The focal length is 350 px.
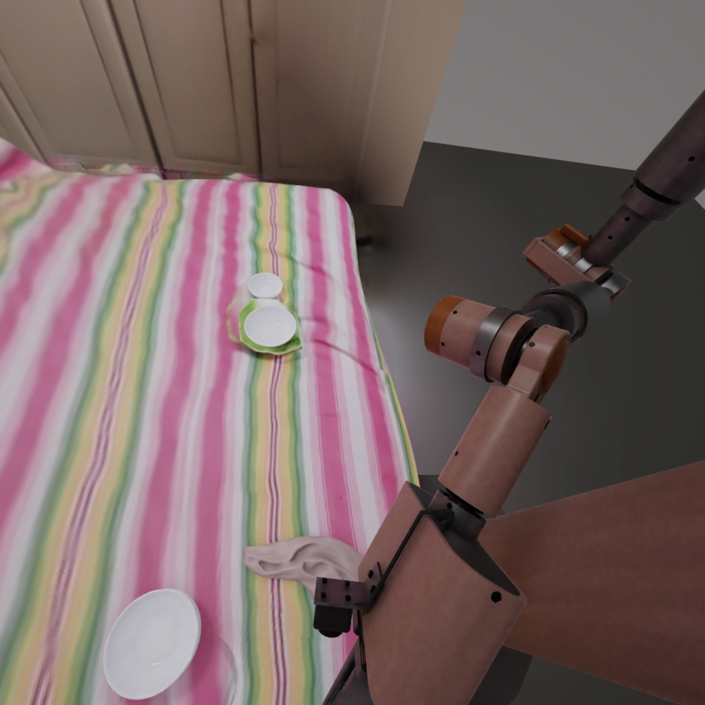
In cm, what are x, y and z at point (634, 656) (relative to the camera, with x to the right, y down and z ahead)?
(22.6, 24.4, 27.8)

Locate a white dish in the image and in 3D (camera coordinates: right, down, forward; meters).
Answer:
[263,326], at (-0.142, -0.041, 0.551)

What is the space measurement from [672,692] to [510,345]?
0.992 ft

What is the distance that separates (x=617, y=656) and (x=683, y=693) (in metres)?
0.042

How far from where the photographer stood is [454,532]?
221mm

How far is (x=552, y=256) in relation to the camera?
0.475 meters

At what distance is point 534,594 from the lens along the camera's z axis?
0.375 meters

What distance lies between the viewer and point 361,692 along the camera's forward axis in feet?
0.710

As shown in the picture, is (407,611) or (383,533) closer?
(407,611)

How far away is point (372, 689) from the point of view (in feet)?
0.569

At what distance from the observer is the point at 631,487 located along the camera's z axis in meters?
0.317

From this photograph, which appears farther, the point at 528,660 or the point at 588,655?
the point at 528,660

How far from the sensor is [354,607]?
0.719 ft

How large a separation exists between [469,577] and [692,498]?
0.204 metres

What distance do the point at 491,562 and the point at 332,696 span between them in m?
0.144

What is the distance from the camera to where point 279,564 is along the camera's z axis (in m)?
0.381

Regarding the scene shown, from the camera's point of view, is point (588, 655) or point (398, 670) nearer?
point (398, 670)

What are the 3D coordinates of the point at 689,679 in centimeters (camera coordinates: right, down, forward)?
(23.7, 23.0, 24.3)
